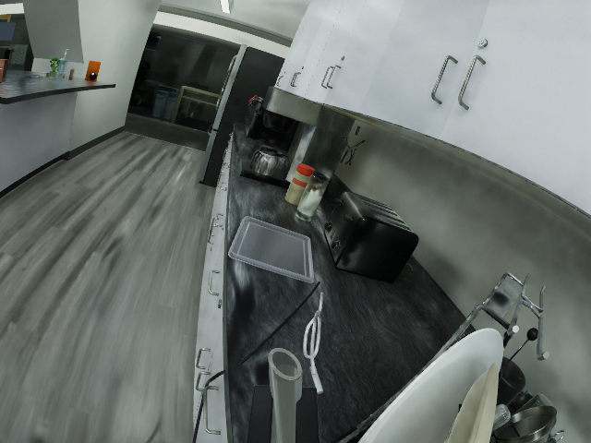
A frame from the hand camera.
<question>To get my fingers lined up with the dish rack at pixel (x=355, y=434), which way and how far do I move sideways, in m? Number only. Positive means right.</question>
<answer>0.060</answer>
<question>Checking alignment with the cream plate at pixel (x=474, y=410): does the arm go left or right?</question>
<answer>right</answer>
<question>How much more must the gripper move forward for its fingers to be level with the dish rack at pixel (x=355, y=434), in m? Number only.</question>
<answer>0.071</answer>
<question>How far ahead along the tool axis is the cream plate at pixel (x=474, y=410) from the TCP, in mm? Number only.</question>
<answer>21</answer>
